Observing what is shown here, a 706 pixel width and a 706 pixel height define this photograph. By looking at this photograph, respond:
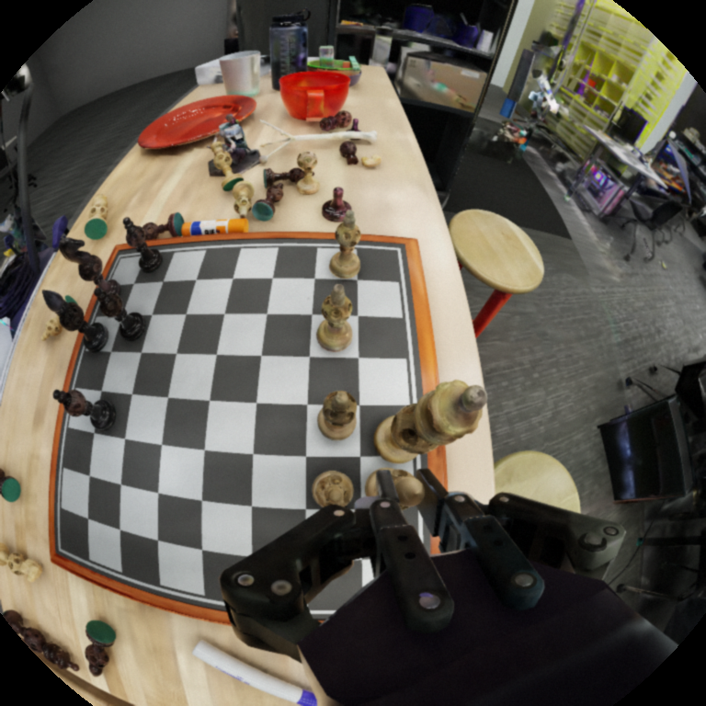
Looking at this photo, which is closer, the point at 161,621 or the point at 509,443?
the point at 161,621

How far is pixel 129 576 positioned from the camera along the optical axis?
14.9cm

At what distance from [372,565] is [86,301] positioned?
402 millimetres

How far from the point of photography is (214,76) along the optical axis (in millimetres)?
558

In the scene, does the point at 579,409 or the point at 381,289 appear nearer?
the point at 381,289

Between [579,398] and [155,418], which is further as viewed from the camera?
[579,398]

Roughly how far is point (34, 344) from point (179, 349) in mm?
262

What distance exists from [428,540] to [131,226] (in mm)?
370

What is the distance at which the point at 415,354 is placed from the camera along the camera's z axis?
25.1 cm

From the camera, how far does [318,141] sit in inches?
16.52

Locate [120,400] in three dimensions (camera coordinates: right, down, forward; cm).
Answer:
(-20.4, 4.2, 20.8)

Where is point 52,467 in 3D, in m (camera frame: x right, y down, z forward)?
(-0.289, 0.110, 0.172)

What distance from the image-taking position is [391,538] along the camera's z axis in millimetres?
78

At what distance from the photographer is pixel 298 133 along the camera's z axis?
1.408 ft

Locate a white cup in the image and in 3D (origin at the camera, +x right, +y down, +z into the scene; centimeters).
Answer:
(241,72), at (-25.4, -63.8, 44.0)

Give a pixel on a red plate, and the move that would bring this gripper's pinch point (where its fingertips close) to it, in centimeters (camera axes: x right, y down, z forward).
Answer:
(190, 129), offset (-35.6, -52.6, 28.0)

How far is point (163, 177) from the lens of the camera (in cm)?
36.4

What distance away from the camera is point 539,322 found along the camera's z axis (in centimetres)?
153.8

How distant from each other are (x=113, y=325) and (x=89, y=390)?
0.069 metres
